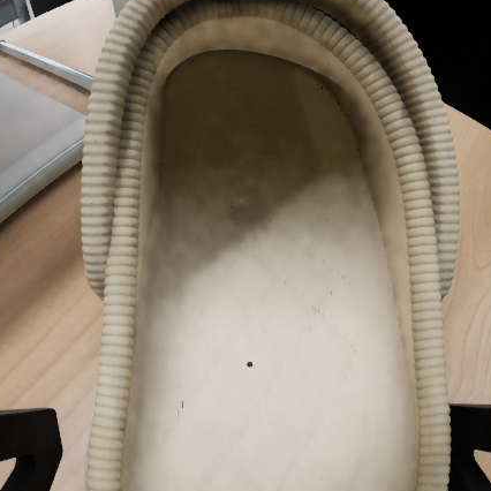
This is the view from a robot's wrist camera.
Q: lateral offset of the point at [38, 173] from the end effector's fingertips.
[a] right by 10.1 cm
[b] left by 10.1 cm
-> [b]
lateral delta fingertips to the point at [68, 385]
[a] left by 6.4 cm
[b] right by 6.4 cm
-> [a]
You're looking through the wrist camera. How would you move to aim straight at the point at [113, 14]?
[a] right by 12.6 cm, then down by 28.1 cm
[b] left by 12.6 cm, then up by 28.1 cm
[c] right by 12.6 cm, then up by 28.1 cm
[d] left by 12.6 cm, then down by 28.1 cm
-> [b]
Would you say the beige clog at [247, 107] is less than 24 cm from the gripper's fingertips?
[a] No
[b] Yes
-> [b]
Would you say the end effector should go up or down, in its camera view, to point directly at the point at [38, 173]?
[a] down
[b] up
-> [b]
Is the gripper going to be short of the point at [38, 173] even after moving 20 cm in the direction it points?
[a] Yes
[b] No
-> [b]
